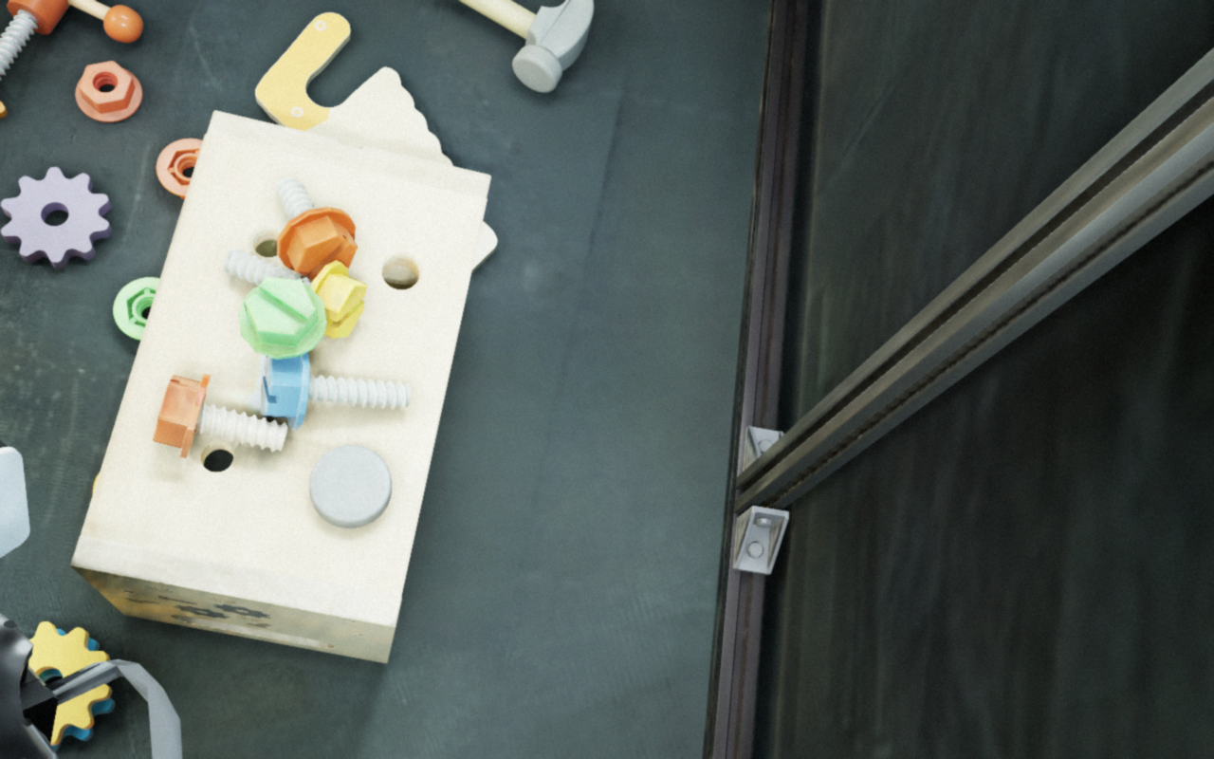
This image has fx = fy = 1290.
**Which has the larger depth value, the purple gear at (x=50, y=189) or the orange screw at (x=186, y=416)?**
purple gear

**How wide is the grey nail at (x=358, y=476) from the gripper's point of view? (in millimetres) Number only.**
32

**How much is the width of the green screw at (x=299, y=313)? (in millimetres) Number only.**
33

